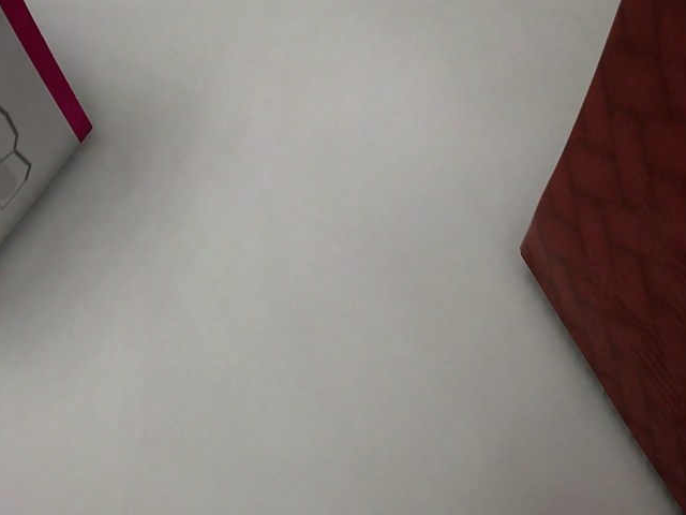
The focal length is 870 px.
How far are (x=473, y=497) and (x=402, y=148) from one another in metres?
0.095

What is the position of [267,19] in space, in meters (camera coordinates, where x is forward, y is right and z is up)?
(0.259, -0.023, 0.071)

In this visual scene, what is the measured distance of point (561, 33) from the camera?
255mm

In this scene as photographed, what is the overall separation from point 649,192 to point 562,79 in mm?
106

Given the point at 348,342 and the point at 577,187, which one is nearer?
the point at 577,187

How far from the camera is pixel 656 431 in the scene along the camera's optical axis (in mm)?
189

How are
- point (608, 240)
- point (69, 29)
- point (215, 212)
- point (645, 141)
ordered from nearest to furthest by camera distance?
point (645, 141) → point (608, 240) → point (215, 212) → point (69, 29)

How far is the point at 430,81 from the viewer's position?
0.249 m

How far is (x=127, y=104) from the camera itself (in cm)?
24.8

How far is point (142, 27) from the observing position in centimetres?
25.8

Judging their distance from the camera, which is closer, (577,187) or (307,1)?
(577,187)

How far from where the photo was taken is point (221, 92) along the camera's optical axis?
24.9 cm

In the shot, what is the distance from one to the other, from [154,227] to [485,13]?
0.116 metres

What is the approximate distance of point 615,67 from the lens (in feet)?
0.477

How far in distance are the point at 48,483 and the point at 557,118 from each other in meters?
0.165

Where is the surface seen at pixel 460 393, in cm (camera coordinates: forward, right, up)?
(21.3, 2.9, -3.3)

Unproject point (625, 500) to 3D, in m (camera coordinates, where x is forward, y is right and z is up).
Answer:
(0.203, 0.066, -0.056)

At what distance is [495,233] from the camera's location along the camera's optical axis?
9.06 inches

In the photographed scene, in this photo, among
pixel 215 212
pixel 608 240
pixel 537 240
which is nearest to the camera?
pixel 608 240

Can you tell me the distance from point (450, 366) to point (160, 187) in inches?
3.63

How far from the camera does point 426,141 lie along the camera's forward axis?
0.241 metres

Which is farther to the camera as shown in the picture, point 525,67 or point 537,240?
point 525,67

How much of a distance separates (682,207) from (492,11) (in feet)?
0.432
